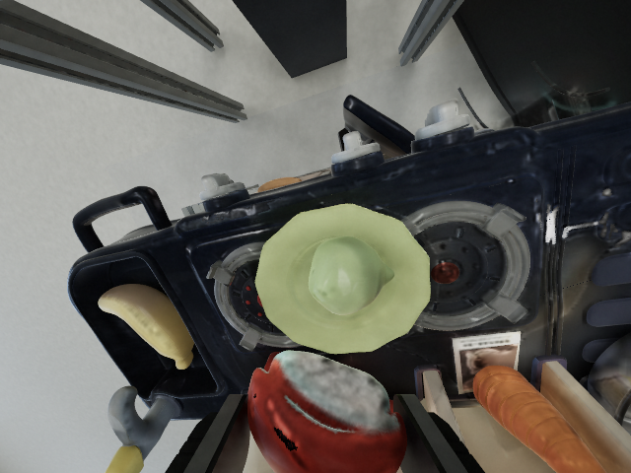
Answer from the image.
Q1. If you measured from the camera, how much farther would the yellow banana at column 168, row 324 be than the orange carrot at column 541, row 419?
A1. Around 5.9 centimeters, I think.

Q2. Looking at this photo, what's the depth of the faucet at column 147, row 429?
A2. Depth: 18.7 centimeters.

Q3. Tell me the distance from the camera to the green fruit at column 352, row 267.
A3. It's roughly 9.5 centimeters from the lens.

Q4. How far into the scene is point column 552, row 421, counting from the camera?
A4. 11.9 centimeters or so.

